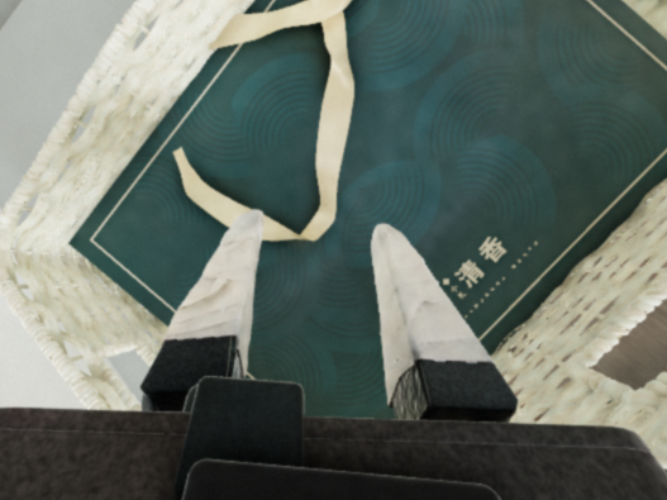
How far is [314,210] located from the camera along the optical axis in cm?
21.3

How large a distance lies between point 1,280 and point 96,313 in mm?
48

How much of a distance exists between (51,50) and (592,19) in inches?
17.83

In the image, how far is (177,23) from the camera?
167 millimetres

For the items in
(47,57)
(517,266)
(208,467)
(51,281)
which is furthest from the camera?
(47,57)

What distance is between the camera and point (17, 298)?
0.148 m

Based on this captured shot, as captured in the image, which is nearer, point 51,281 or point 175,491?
point 175,491

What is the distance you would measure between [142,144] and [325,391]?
0.193 meters

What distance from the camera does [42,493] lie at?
0.133 ft

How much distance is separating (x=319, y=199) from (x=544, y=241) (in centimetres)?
13.5

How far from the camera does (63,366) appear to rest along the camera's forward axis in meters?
0.139

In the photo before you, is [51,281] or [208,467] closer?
[208,467]

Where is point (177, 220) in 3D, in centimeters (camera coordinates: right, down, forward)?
(-9.9, -1.9, 20.4)

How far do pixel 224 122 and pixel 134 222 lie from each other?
3.30 inches

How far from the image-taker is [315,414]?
0.225 metres

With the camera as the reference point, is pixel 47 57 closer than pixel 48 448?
No

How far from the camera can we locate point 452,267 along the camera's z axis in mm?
225

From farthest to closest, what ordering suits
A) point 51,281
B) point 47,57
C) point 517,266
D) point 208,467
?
point 47,57, point 517,266, point 51,281, point 208,467

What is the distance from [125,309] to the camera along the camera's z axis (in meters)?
0.207

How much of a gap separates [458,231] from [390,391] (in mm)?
154

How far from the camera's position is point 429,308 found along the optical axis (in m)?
0.089

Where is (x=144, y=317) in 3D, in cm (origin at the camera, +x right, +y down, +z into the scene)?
(-12.8, 4.5, 21.7)

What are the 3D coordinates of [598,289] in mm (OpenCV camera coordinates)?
(126, 19, 195)
